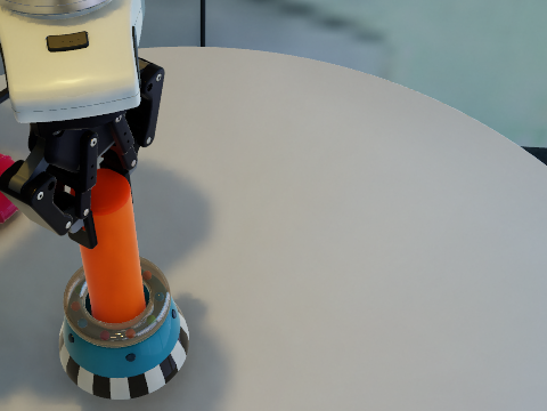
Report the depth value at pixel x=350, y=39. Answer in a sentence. Pixel x=350, y=39 is at a depth of 82.7 inches.
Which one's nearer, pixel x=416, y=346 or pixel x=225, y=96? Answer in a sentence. From the camera's viewpoint, the closer of pixel x=416, y=346 and pixel x=225, y=96 is pixel x=416, y=346.
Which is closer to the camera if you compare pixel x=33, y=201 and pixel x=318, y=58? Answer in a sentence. Pixel x=33, y=201 and pixel x=318, y=58 differ in depth, and the closer of them is pixel x=33, y=201.
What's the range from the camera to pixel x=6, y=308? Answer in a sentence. Pixel x=6, y=308 is at a depth of 33.6 inches.
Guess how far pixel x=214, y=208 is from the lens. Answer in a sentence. From the lens, pixel x=214, y=208 is about 36.9 inches away.
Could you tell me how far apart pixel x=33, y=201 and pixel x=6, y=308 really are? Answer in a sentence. The 3D distance between pixel x=33, y=201 and pixel x=6, y=308 comes to 12.3 inches.
